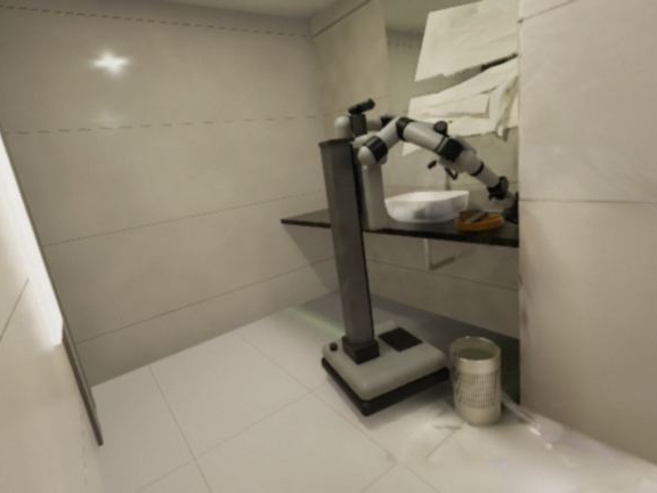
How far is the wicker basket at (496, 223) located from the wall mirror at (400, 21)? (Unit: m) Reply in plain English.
Measured in 3D, the distance from the wicker basket at (496, 223) to the wall mirror at (400, 21) is 1.42 metres.
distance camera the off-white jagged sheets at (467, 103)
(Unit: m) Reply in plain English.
Seen from the camera, the off-white jagged sheets at (467, 103) lies at a depth of 1.93 metres.
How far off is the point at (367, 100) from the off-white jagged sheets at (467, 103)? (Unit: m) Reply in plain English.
The distance from the off-white jagged sheets at (467, 103) to the point at (367, 100) is 0.78 metres.
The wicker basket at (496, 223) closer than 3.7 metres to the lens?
yes
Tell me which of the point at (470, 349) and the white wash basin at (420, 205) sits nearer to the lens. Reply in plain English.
Between the point at (470, 349) and the white wash basin at (420, 205), the one that comes first in depth is the point at (470, 349).
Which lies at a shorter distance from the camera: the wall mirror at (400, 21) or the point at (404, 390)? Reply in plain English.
Of the wall mirror at (400, 21) and the point at (404, 390), the camera is closer to the point at (404, 390).
